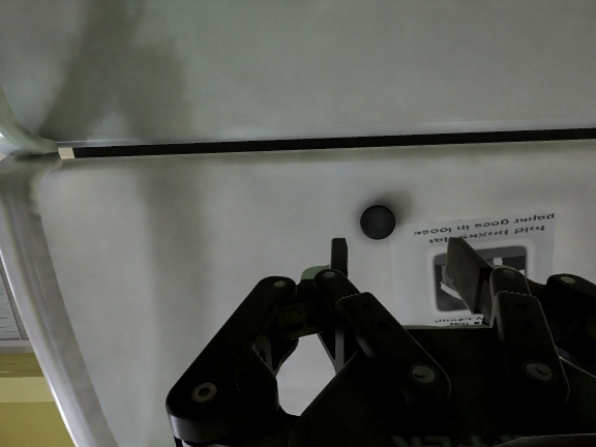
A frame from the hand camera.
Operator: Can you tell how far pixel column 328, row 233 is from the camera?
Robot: 266 millimeters
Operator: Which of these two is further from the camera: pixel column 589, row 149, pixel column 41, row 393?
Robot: pixel column 41, row 393
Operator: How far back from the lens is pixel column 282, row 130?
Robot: 249 millimeters
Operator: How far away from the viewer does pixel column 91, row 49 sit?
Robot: 251 millimeters
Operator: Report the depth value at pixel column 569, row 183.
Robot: 230 millimeters
